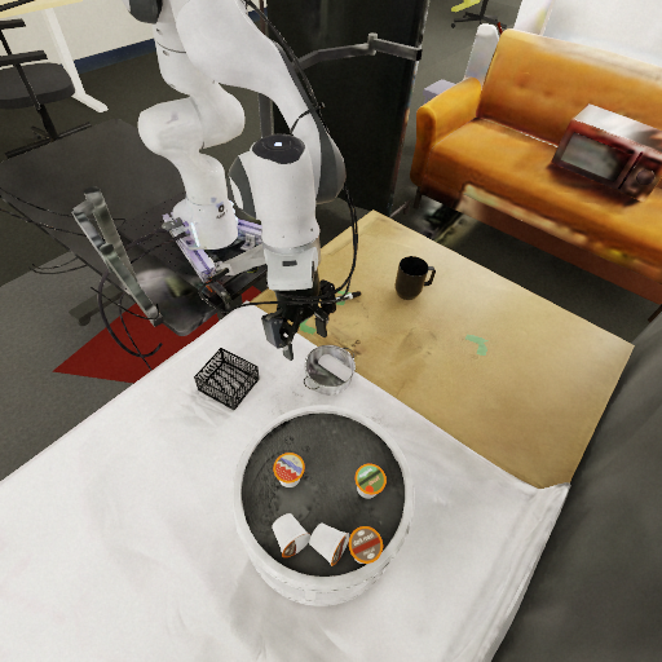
the black mesh container seen at <234, 404> vs the black mug seen at <414, 270>, which is further away
=> black mug
How far is point <145, 451> from me, looking through this camera, in inches? A rough figure will do. Just the number.
=> 36
How far does the coffee pod seen at <290, 476> lie from the point of view of this shot, in inches? A rough figure will do. Just the number.
=> 27
Could you check if the silver metal pot seen at <322, 375> is closer to the camera than 26 inches? Write 1 for yes and 0 for no.
=> 0
Depth comparison between point <204, 220> and point <129, 547>: which is farther?
=> point <204, 220>
